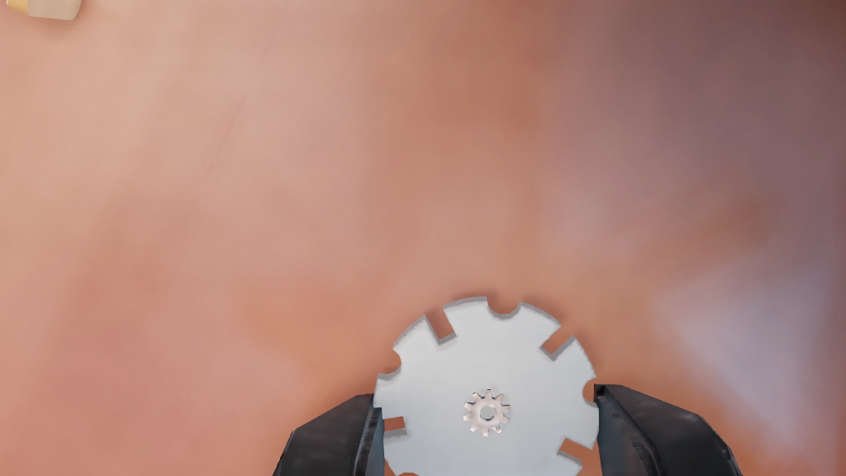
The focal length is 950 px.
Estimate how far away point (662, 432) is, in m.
0.10
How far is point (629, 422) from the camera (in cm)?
10.3
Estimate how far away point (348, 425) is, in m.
0.10
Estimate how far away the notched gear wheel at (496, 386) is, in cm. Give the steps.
True size ≈ 2.6 cm
Opposite edges: (375, 386), (584, 386)
Size in the image = 584 − 375 = 209 px
Depth = focal length × true size / size in the image = 950 × 2.6 / 209 = 11.8 cm
